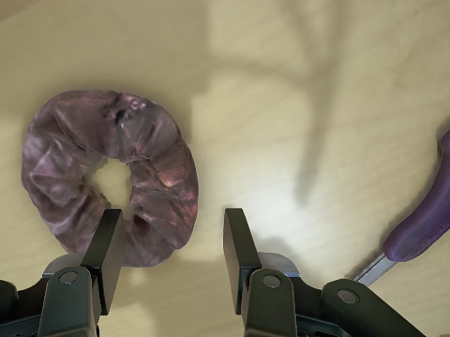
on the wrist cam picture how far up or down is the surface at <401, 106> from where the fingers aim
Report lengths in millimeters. up by 42
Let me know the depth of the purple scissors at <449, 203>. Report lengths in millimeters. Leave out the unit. 174
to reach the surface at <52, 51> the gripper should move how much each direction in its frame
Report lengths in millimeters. left by 62; up by 70; forward by 52
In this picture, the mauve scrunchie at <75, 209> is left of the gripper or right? left
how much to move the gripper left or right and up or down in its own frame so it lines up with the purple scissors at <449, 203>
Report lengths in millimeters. right by 157; down by 12
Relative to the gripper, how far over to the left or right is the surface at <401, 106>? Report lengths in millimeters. right by 121
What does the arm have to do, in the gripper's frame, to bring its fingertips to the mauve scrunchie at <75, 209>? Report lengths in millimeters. left by 56; down by 12; forward by 33
